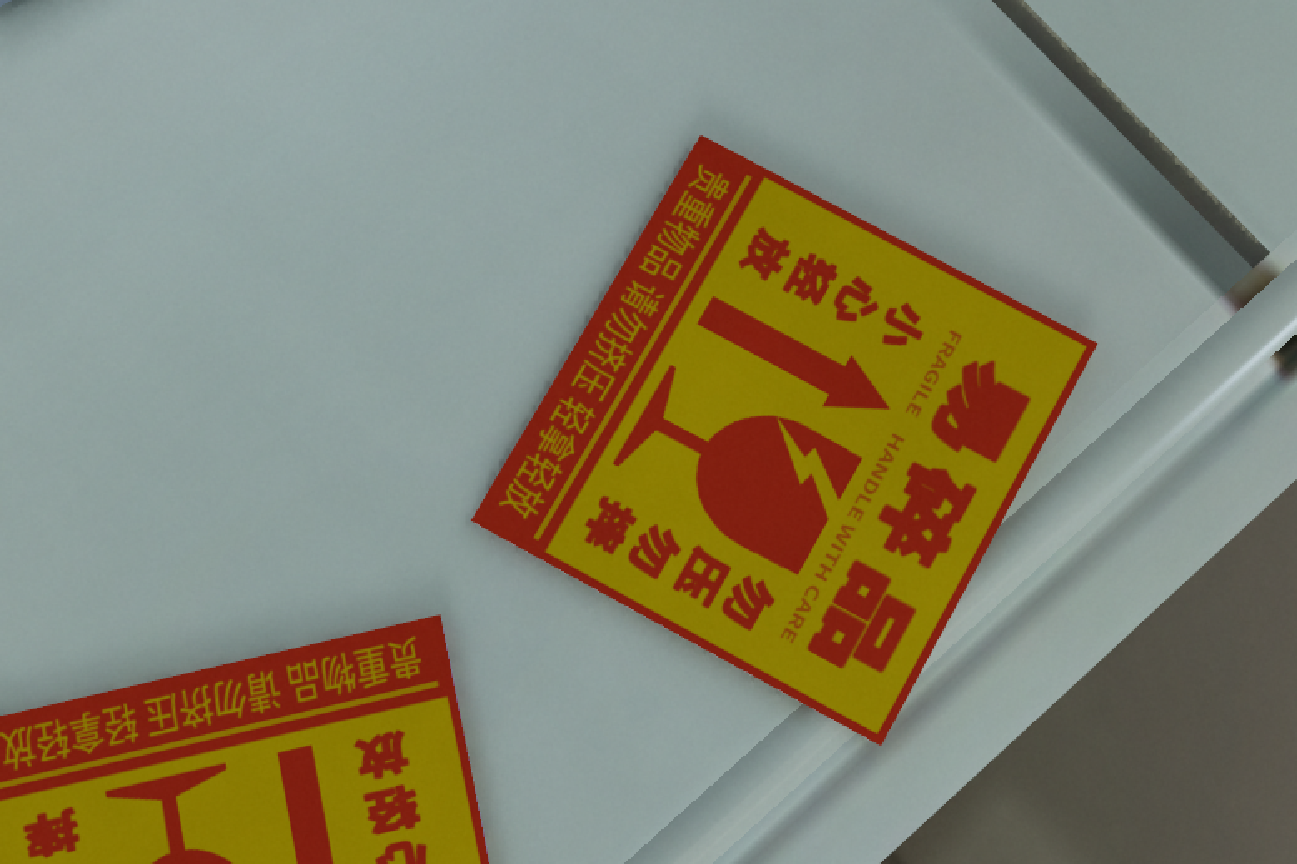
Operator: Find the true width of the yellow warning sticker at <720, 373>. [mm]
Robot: About 49 millimetres, judging by the image.
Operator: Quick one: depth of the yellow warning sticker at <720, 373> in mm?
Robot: It's roughly 206 millimetres from the lens.
